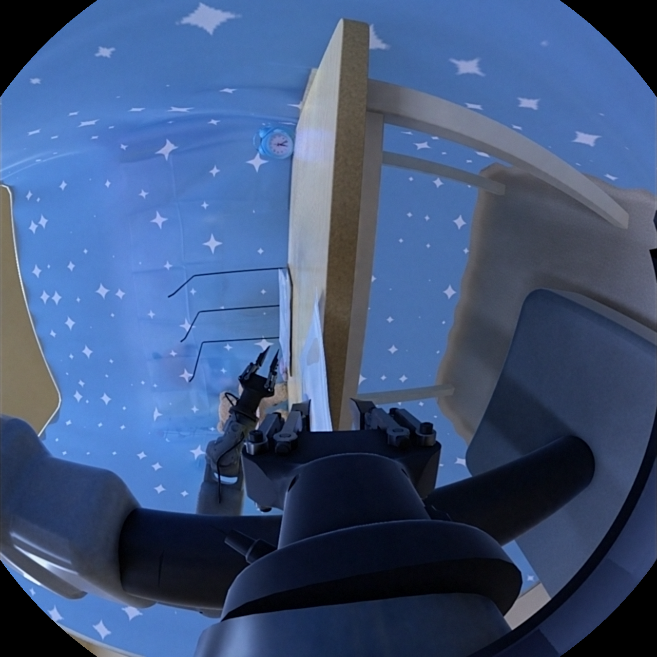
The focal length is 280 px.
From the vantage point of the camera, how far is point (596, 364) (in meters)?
0.33

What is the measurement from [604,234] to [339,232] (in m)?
0.75

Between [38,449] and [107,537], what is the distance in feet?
0.57

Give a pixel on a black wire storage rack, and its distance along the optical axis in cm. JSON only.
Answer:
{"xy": [289, 272], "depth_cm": 70.8}

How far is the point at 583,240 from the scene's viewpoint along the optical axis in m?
0.50

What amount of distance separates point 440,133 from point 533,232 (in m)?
0.68

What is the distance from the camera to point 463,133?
241 mm

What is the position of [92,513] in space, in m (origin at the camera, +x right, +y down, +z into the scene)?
(-0.248, 0.195, 0.168)

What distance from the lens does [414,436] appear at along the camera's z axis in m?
0.12

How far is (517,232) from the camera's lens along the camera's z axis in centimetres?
75.1

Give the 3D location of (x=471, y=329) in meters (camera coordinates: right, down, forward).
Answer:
(0.594, 0.005, 1.046)

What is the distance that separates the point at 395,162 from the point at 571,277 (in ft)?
2.00

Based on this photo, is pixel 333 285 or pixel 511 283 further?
pixel 511 283

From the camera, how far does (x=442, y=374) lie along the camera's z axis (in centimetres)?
126.3

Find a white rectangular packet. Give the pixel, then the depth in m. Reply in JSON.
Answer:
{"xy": [313, 348], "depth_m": 0.309}

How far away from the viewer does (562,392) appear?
15.85 inches

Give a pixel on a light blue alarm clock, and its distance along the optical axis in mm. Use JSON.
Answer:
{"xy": [283, 139], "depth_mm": 627}

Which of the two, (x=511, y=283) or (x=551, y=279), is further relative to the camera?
(x=511, y=283)

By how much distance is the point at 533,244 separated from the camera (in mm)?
690
